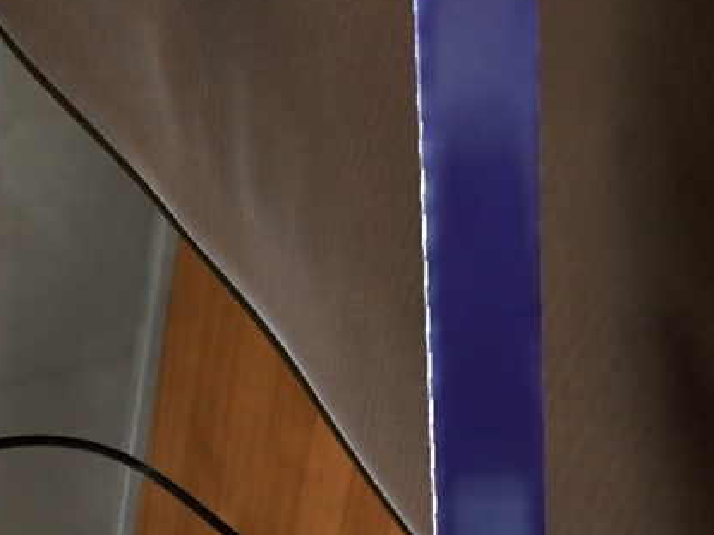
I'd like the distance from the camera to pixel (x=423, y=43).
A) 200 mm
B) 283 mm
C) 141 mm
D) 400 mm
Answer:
C)
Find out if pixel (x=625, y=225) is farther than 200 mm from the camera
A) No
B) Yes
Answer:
B)
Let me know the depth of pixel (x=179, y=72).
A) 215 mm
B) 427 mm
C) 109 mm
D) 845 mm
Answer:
B)
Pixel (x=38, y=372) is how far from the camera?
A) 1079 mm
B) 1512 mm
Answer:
B)
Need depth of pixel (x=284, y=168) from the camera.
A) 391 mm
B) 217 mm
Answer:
A)
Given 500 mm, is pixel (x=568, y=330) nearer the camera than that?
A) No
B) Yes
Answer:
B)
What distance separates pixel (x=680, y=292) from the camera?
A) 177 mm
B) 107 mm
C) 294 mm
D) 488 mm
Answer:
C)
